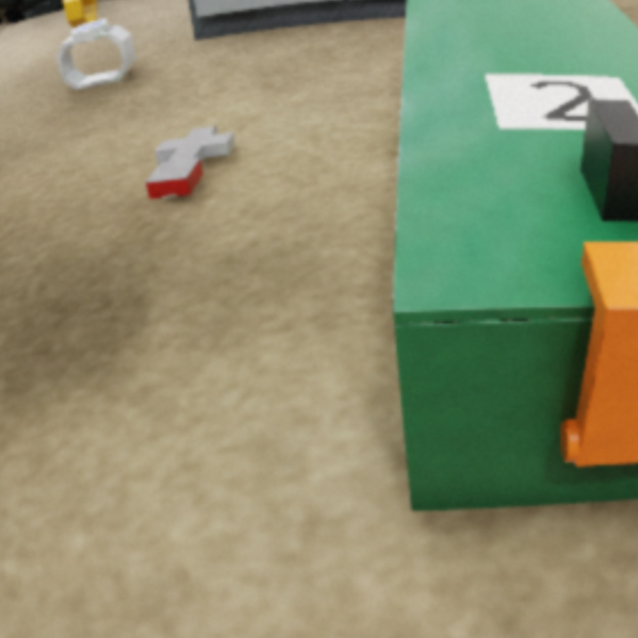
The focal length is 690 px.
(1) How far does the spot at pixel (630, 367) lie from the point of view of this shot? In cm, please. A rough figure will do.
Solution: 10 centimetres
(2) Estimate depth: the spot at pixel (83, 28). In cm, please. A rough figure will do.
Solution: 40 centimetres
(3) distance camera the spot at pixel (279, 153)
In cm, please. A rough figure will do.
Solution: 29 centimetres
